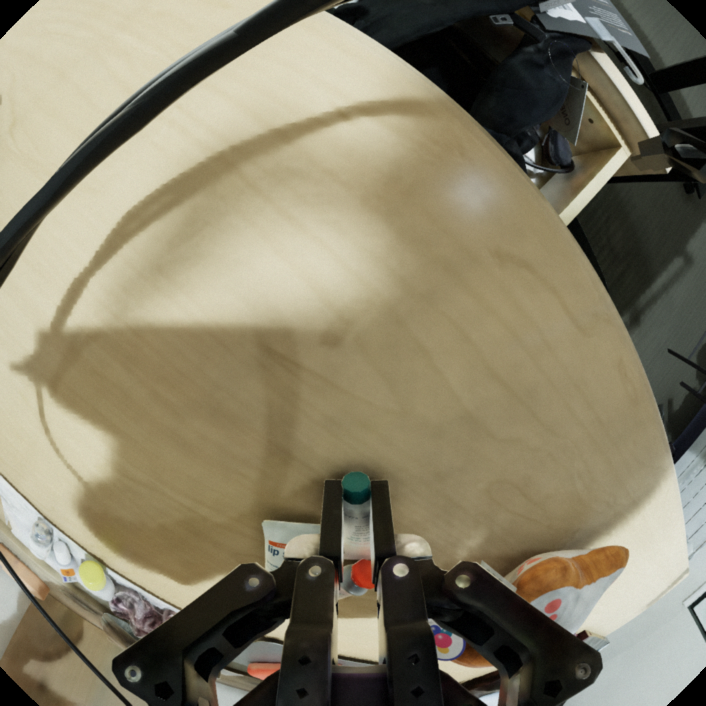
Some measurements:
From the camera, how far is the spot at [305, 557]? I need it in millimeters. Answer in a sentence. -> I'd say 90mm.
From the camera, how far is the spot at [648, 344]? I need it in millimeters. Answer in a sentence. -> I'd say 913mm.
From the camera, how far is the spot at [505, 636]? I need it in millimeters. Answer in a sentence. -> I'd say 58mm.
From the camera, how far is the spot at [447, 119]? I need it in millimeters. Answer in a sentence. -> I'd say 79mm.
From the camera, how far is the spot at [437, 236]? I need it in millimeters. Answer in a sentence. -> I'd say 93mm.
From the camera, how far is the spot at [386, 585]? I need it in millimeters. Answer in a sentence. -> I'd say 75mm.
